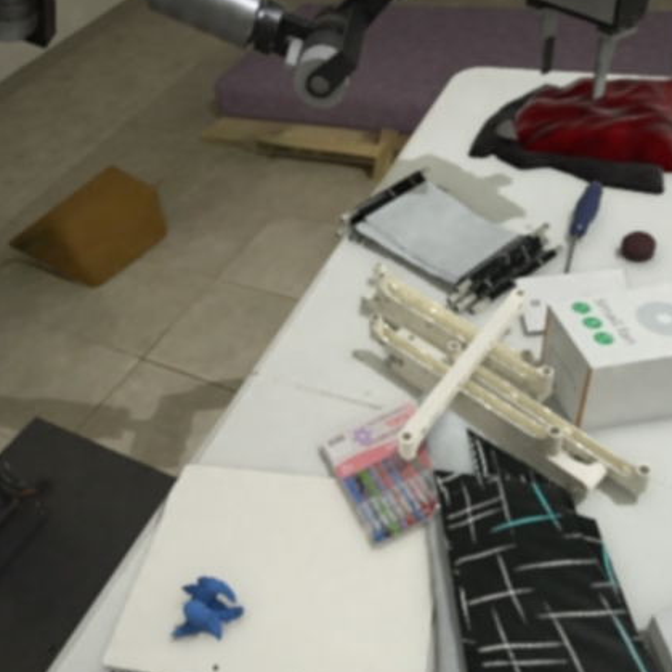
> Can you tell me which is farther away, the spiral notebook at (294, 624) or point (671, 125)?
Farther: point (671, 125)
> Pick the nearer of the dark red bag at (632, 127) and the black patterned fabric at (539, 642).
Closer: the black patterned fabric
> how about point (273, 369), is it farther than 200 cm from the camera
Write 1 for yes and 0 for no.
0
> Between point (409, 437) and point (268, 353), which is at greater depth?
It would be point (268, 353).
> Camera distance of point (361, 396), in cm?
Around 81.5 cm.
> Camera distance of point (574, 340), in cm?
About 69.2 cm.
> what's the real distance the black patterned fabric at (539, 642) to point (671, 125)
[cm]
They're about 87.8 cm apart.
